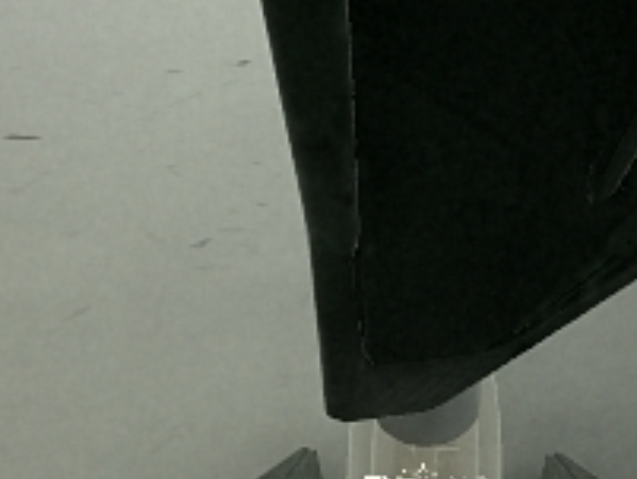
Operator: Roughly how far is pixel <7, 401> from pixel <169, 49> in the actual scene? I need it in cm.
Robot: 20.2
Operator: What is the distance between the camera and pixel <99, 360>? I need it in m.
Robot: 0.147
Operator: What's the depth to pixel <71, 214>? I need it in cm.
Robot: 19.5
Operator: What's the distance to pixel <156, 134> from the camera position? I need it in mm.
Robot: 231
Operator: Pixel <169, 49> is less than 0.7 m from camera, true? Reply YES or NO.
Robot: YES
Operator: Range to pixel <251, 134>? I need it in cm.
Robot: 22.5
